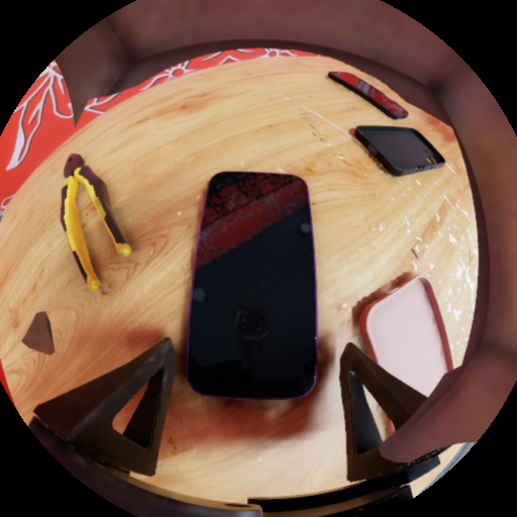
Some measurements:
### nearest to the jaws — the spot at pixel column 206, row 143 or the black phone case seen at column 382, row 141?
The spot at pixel column 206, row 143.

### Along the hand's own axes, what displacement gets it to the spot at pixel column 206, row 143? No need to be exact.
Left 5 cm / up 12 cm / forward 12 cm.

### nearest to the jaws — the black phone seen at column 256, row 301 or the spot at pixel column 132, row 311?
The black phone seen at column 256, row 301.

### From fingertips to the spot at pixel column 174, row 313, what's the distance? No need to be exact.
6 cm.

